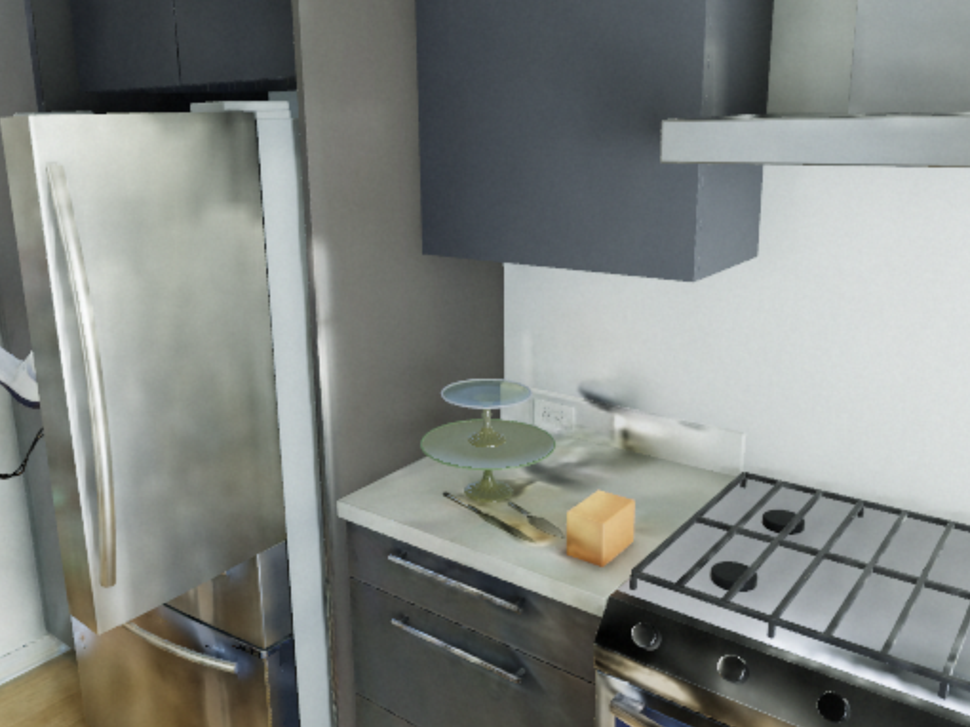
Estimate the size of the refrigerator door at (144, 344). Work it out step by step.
Actual size ≈ 86.9 cm
Endpoints: (127, 114), (165, 601)
Apparent size = √((165 − 127)² + (601 − 114)²) = 488 px
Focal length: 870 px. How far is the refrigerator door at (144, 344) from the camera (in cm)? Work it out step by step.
Distance from the camera = focal length × actual size / apparent size = 870 × 86.9 / 488 = 154.9 cm
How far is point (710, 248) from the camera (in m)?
1.665
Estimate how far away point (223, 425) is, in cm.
166.5
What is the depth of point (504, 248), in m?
1.886
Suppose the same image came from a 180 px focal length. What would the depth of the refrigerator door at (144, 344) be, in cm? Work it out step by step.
Distance from the camera = focal length × actual size / apparent size = 180 × 86.9 / 488 = 32.1 cm
